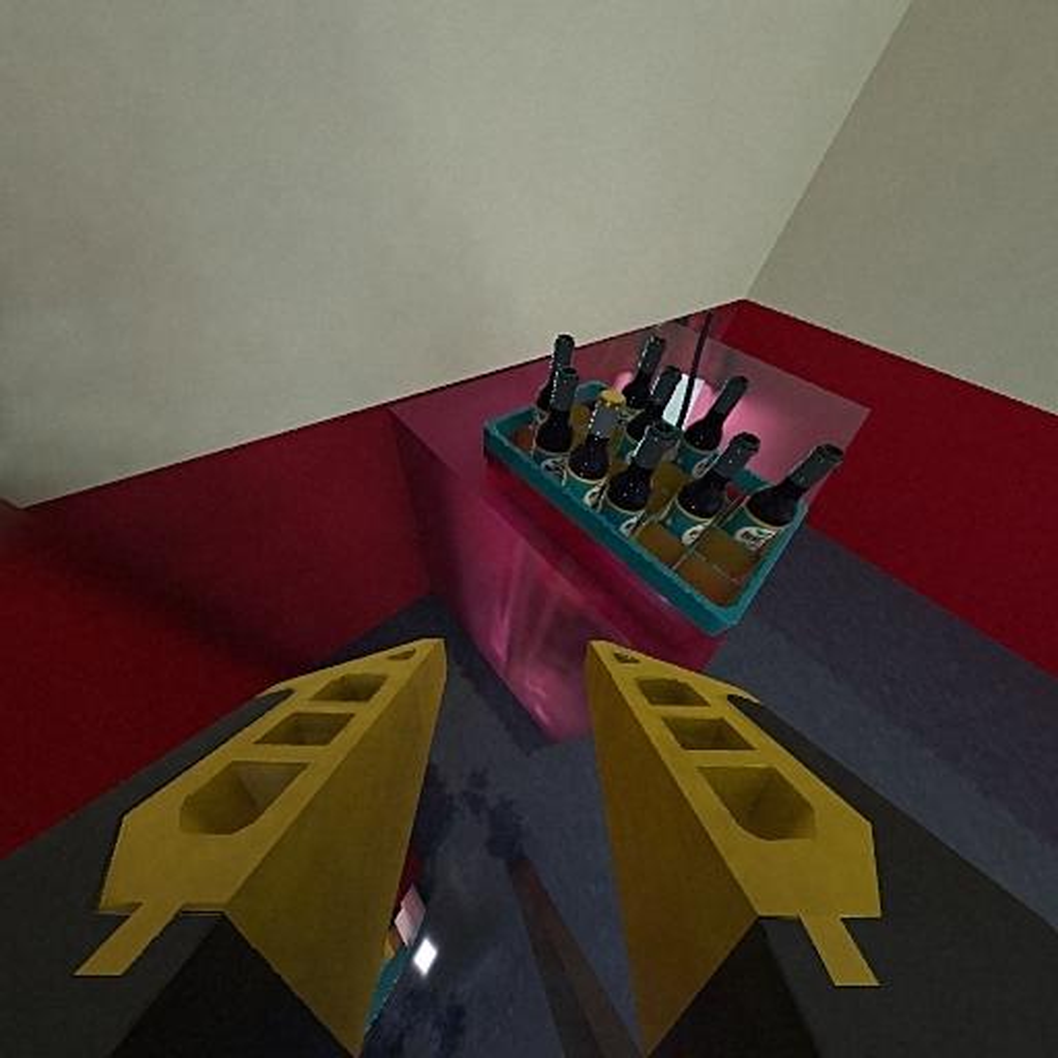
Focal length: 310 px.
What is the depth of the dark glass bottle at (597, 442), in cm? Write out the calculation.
Actual size ~ 12.4 cm
Endpoints: (576, 493), (620, 392)
Apparent size = sqrt((620 - 576)**2 + (493 - 392)**2) = 110 px
Depth = focal length * actual size / apparent size = 310 * 12.4 / 110 = 34.9 cm
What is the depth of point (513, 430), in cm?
50.1
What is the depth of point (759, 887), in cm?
2.9
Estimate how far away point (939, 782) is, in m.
1.064
